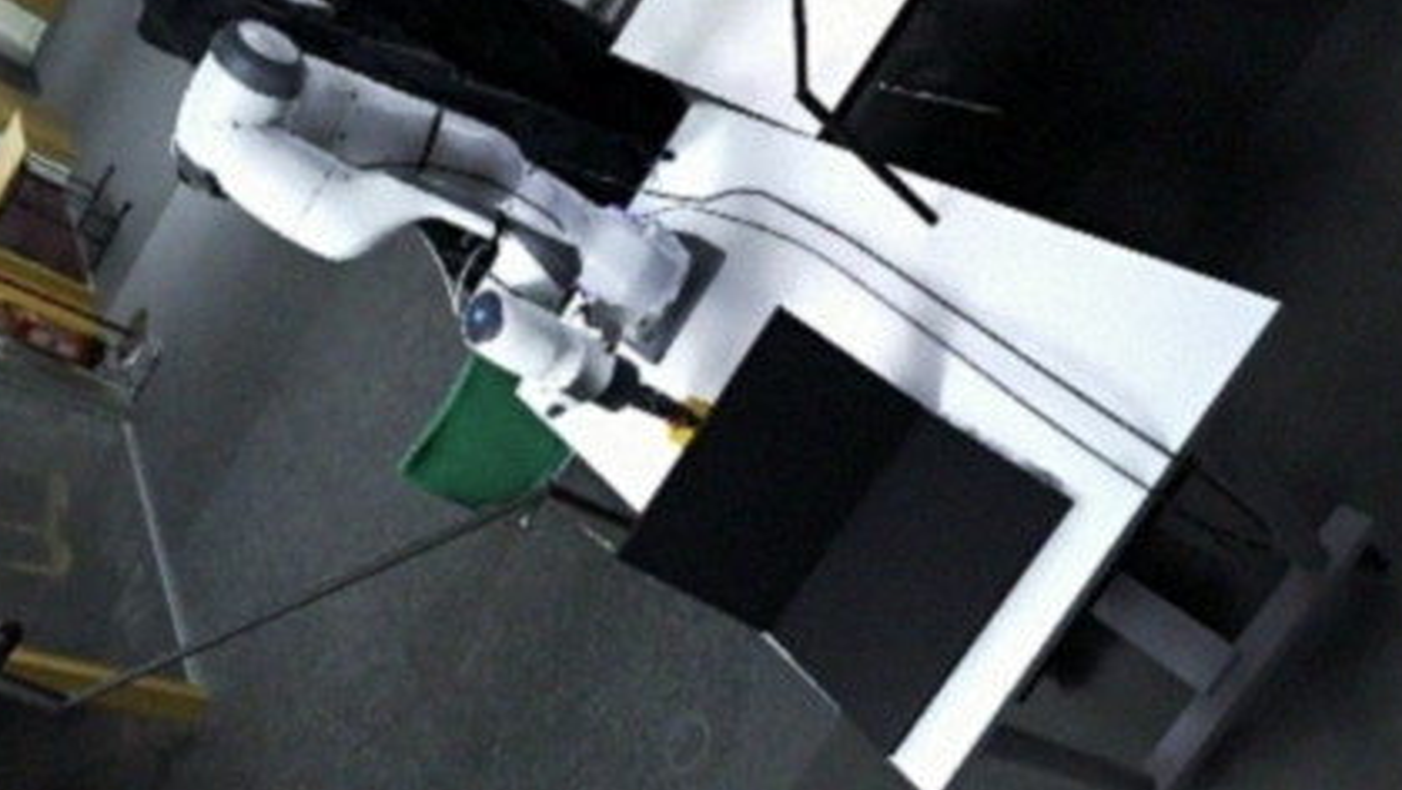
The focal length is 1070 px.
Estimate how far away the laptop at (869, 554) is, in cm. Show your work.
Real size ≈ 38.1 cm
Endpoints: (693, 436), (983, 630)
Size in the image = sqrt((983 - 693)^2 + (630 - 436)^2) = 349 px
Depth = focal length * real size / size in the image = 1070 * 38.1 / 349 = 116.8 cm
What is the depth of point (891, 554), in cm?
123.7
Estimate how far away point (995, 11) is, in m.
2.547
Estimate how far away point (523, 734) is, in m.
2.802
